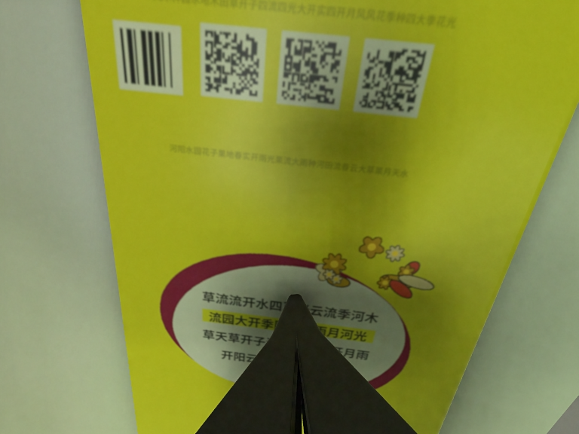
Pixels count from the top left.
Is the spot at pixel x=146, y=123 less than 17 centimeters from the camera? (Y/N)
Y
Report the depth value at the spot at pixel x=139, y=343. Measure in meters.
0.131 meters
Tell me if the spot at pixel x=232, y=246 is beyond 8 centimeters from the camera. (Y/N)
Y
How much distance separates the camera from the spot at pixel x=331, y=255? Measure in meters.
0.109 meters
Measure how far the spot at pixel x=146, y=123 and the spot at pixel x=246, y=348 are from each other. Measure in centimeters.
10.5 centimeters
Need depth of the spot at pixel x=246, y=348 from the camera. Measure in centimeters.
12.8 centimeters
